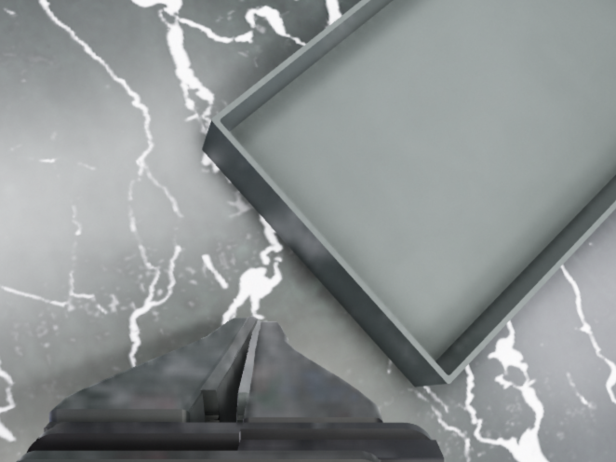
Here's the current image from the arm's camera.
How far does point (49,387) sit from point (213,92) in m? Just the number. 0.098
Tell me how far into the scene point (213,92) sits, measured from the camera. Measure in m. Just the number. 0.247
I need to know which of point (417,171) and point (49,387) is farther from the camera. point (417,171)
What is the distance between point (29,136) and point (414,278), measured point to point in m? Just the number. 0.120
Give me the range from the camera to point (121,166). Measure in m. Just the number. 0.235
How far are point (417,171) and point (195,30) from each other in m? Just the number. 0.081
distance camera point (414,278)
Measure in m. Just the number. 0.246
